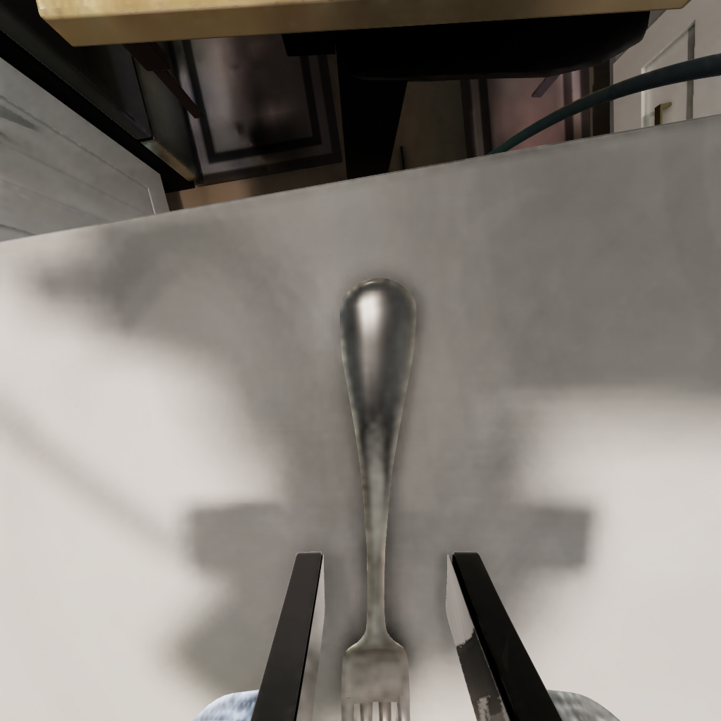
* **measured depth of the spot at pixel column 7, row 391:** 8.4 centimeters
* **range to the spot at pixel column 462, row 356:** 8.2 centimeters
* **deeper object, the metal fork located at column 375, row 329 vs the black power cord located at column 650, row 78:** the black power cord
